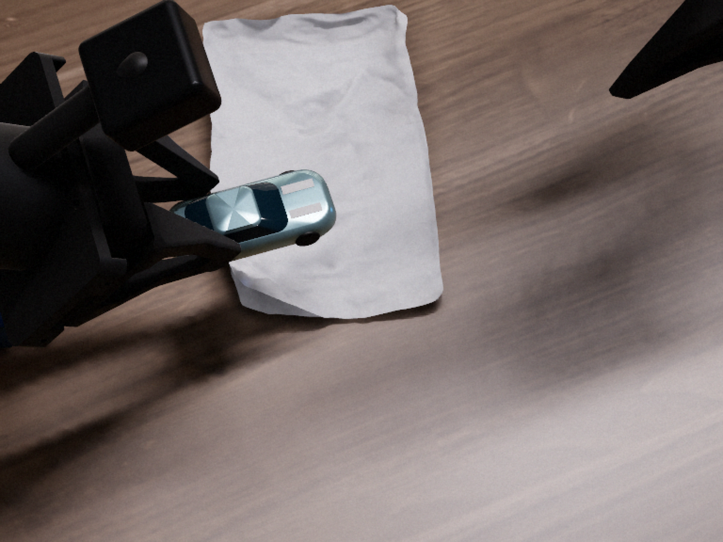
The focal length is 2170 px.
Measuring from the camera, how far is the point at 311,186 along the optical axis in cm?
92.8

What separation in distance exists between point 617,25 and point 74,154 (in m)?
0.34

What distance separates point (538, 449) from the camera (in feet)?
3.18

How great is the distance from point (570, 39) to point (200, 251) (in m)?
0.26

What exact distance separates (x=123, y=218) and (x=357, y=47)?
249mm

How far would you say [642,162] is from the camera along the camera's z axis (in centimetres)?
103.0

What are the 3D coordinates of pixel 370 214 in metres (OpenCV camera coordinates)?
(0.004, -0.027, 1.013)

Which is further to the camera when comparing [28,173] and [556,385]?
[556,385]

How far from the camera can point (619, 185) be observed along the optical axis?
1.02m

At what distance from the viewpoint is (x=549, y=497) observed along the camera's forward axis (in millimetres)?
959

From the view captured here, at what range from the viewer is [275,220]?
3.012 ft

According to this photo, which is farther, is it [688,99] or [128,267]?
[688,99]

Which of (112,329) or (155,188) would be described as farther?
(112,329)

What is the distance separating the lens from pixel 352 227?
1009 mm

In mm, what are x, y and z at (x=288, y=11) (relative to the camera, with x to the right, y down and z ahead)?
(-36, -127, 1060)

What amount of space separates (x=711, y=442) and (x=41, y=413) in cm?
30.0

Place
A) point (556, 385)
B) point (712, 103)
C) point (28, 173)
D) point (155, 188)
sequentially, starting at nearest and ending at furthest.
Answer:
1. point (28, 173)
2. point (155, 188)
3. point (556, 385)
4. point (712, 103)

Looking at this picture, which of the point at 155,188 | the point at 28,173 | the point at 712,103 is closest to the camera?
the point at 28,173

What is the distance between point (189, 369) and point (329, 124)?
139 mm

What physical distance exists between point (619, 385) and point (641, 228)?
80 millimetres

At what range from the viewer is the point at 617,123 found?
40.87 inches

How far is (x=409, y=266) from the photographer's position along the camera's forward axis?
100.2cm

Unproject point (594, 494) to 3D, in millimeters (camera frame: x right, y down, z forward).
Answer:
(103, 99, 960)
